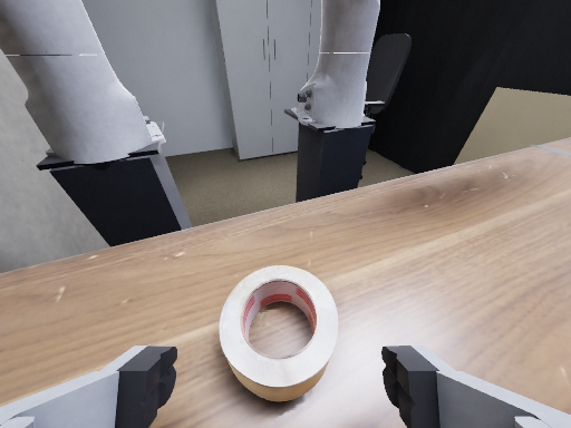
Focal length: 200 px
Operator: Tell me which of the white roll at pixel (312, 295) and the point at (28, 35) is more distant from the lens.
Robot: the point at (28, 35)
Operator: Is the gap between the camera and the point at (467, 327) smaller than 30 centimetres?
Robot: yes
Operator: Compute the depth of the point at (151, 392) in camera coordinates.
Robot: 6.4 centimetres
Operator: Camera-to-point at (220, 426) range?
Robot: 10.0 centimetres
